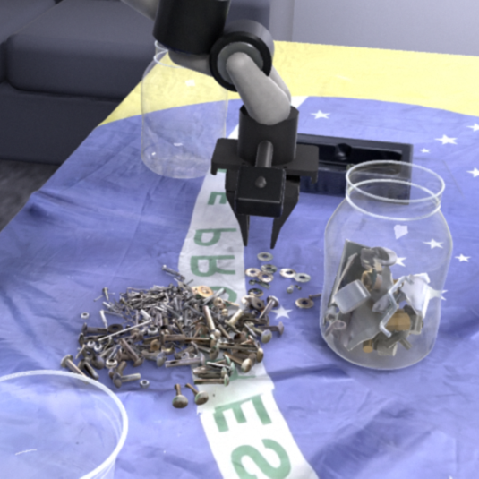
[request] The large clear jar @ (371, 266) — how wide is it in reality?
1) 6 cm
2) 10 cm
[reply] 2
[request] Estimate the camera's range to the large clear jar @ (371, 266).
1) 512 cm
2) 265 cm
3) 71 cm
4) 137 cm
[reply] 3
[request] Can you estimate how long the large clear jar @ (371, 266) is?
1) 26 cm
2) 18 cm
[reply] 2
